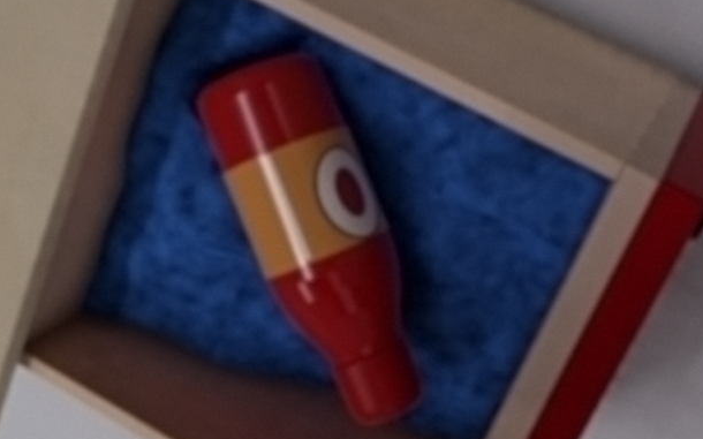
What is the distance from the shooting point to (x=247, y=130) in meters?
0.204

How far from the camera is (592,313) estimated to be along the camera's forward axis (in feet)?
0.570

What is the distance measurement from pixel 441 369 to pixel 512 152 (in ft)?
0.193

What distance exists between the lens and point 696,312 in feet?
0.860

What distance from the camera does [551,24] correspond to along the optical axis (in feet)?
0.774

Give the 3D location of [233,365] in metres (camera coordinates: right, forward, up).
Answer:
(-0.029, 0.252, -0.036)

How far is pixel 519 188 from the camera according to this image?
0.215m

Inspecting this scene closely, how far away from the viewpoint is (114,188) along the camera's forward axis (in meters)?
0.236

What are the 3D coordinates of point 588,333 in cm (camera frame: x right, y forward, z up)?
(4.4, 17.5, -2.1)

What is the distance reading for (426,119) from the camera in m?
0.217

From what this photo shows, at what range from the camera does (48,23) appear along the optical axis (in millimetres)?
195

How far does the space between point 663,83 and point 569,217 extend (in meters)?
0.042

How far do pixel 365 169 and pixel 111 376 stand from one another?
76mm

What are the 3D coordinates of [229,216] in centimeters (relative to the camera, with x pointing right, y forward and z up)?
(-2.7, 22.7, 0.1)

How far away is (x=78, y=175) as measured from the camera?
220mm

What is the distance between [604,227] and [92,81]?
10.3 centimetres

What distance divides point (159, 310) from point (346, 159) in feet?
0.232
